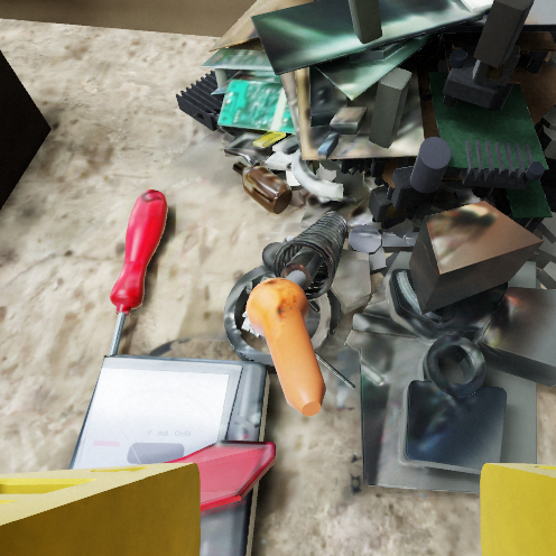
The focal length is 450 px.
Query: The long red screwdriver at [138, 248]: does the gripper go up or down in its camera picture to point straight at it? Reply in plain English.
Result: In the wrist camera image, pointing straight at the long red screwdriver requires the gripper to move up.
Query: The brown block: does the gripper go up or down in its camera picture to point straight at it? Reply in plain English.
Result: In the wrist camera image, pointing straight at the brown block requires the gripper to move up.
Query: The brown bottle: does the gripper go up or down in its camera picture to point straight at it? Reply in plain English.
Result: In the wrist camera image, pointing straight at the brown bottle requires the gripper to move up.
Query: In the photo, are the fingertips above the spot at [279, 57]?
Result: No.
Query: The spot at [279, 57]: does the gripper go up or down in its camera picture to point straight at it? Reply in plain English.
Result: In the wrist camera image, pointing straight at the spot at [279, 57] requires the gripper to move up.
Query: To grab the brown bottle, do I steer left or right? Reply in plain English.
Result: Relative to the gripper, the brown bottle is on the left.
